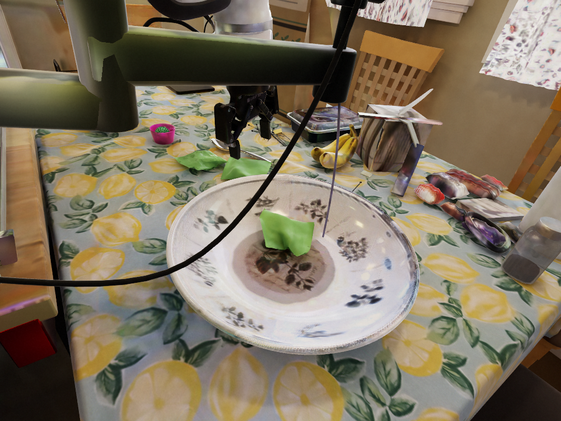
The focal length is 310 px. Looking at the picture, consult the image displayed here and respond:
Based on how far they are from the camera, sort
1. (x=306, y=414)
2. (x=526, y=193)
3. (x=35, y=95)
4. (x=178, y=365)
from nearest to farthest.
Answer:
1. (x=35, y=95)
2. (x=306, y=414)
3. (x=178, y=365)
4. (x=526, y=193)

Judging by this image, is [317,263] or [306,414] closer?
[306,414]

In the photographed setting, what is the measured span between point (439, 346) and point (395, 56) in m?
1.413

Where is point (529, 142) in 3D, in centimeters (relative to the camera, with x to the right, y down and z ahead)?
(94.0, -25.7, 118.8)

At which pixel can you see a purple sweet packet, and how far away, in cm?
(493, 238), 56.8 cm

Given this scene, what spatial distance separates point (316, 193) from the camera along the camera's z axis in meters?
0.569

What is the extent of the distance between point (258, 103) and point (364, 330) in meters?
0.402

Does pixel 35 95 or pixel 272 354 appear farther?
pixel 272 354

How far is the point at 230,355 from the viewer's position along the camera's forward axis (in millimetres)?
364

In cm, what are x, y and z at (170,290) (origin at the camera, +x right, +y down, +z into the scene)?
(-14.9, 10.9, 42.7)

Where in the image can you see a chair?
[395,47]

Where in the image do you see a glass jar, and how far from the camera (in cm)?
(530, 260), 49.1 cm

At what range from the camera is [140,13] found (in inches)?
58.28

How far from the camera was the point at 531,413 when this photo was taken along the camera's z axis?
60.4 cm

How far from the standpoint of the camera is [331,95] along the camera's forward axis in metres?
0.256

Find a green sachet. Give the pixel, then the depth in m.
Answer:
(204, 163), 0.688 m

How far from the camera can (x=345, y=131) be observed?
889 mm

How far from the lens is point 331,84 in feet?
0.823

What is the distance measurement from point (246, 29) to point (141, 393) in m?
0.468

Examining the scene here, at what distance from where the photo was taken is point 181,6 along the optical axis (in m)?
0.390

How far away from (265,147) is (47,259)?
21.58 inches
